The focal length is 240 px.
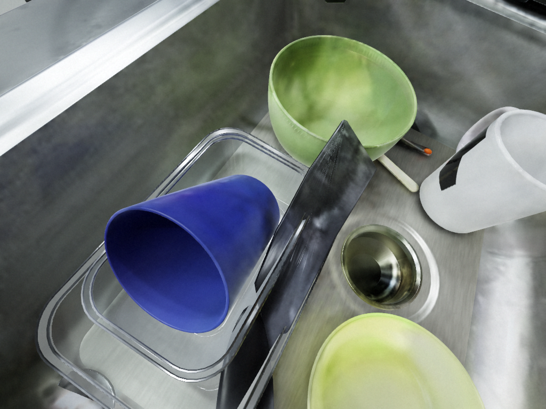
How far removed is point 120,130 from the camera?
0.168m

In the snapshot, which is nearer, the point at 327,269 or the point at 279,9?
the point at 327,269

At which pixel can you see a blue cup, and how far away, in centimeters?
(179, 235), 18.1 centimeters

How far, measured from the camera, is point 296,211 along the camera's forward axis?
17.8 centimetres

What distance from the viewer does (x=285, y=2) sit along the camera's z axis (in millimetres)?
283

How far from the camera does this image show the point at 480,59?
10.69 inches

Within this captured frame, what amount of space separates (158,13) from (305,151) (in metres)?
0.146

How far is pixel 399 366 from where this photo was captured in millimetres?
207

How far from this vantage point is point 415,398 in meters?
0.197

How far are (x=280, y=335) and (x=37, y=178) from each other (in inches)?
6.68

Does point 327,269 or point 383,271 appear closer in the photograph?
point 327,269

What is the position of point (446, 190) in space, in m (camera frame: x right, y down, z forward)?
(0.177, -0.014, 0.248)

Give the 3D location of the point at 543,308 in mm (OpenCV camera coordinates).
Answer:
(242, 93, 218)

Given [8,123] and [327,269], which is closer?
[8,123]

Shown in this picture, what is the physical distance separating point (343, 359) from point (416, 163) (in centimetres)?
24.6

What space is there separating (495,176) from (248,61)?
0.870 ft

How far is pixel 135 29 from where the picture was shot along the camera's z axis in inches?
6.15

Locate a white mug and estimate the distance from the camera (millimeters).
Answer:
(481,177), 211 millimeters

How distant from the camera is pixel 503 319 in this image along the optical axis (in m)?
0.232

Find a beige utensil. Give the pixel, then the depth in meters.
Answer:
[409,182], 0.296 meters

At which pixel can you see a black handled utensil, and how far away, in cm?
(338, 183), 18.5 cm
